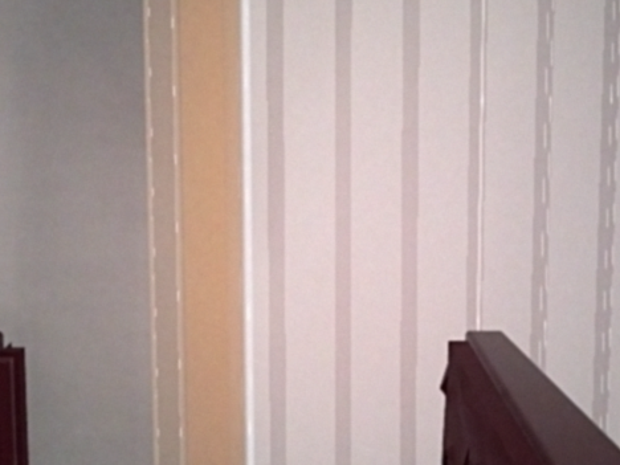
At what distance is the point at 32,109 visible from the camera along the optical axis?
15.0cm

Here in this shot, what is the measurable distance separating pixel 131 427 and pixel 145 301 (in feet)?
0.067

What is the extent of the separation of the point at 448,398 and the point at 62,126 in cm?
8.1

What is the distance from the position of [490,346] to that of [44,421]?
0.086m

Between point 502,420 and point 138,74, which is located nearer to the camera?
point 502,420

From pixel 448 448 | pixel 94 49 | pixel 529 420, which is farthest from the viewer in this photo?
pixel 94 49

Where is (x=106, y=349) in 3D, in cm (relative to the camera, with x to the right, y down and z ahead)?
(-3.2, 1.8, 15.5)

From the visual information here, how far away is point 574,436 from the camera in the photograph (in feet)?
0.235

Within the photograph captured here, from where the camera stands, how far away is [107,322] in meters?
0.155

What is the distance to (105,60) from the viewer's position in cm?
14.9

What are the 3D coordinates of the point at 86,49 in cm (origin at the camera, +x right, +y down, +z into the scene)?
(-3.4, -2.7, 14.9)

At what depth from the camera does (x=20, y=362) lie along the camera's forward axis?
0.100 m

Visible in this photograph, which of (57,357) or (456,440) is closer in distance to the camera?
(456,440)

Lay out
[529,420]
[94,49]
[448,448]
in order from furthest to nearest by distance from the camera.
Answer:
[94,49]
[448,448]
[529,420]

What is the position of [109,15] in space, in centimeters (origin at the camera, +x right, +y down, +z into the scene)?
(-3.0, -3.3, 14.8)

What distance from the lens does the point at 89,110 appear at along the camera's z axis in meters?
0.150

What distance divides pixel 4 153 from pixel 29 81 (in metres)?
0.012

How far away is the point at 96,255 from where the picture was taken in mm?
153

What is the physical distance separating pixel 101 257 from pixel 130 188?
12mm

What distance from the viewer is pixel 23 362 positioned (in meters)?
0.101

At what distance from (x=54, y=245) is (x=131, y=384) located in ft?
0.081

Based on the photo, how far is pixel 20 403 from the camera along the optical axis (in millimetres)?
100

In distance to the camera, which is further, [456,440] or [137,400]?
[137,400]
